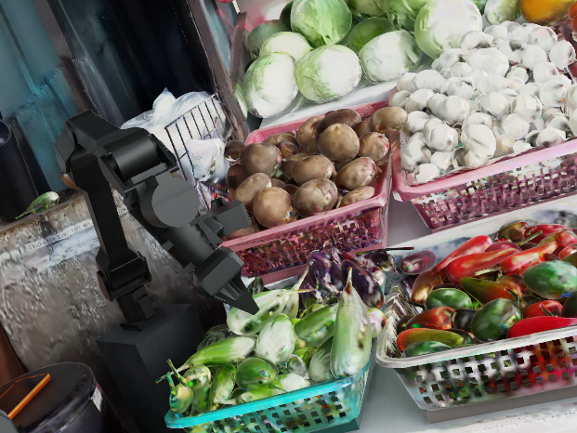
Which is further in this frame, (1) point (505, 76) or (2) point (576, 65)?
(1) point (505, 76)

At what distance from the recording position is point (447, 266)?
108.7 centimetres

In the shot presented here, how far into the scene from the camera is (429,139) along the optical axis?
120.8 cm

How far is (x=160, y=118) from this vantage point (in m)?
1.58

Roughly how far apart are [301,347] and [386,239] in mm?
342

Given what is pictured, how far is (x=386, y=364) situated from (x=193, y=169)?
563 mm

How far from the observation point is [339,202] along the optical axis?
124.1 cm

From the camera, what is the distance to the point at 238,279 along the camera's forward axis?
98.2 centimetres

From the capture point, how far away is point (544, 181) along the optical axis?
1.18 m

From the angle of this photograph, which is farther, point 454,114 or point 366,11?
point 366,11

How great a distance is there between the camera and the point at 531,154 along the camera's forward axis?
1.14 metres

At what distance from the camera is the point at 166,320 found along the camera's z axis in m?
1.40

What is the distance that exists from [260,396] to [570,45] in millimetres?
788

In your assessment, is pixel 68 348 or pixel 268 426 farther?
pixel 68 348

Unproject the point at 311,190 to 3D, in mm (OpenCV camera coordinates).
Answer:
(35, -40, 1215)

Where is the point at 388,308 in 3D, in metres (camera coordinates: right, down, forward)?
(0.136, 0.126, 1.087)

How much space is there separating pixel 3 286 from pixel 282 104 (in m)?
0.70
